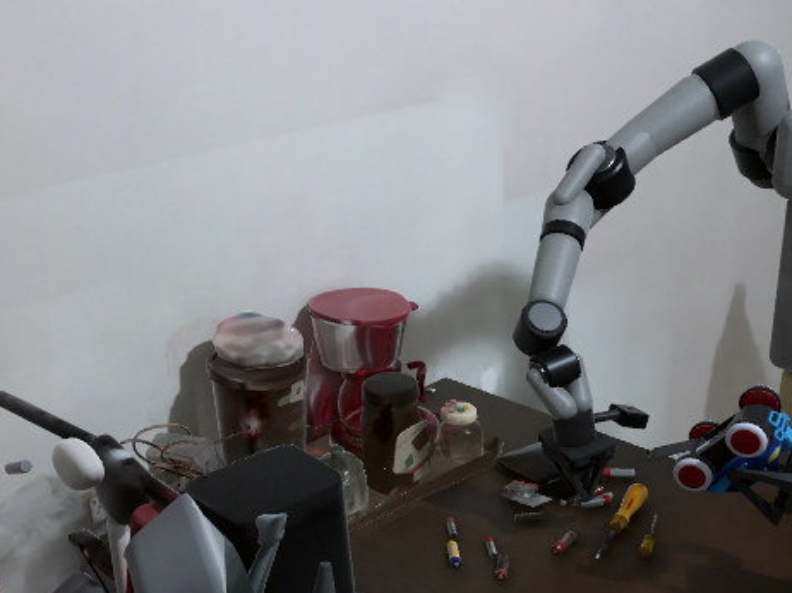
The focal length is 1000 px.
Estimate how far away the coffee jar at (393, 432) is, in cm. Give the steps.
Real size ≈ 10.7 cm
Opposite edges: (361, 434), (430, 431)
Apparent size = sqrt((430 - 361)^2 + (434 - 431)^2) = 69 px
Depth = focal length * real size / apparent size = 1000 * 10.7 / 69 = 155.1 cm
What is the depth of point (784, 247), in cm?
153.2
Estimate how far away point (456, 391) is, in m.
1.928
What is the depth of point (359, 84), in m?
1.693
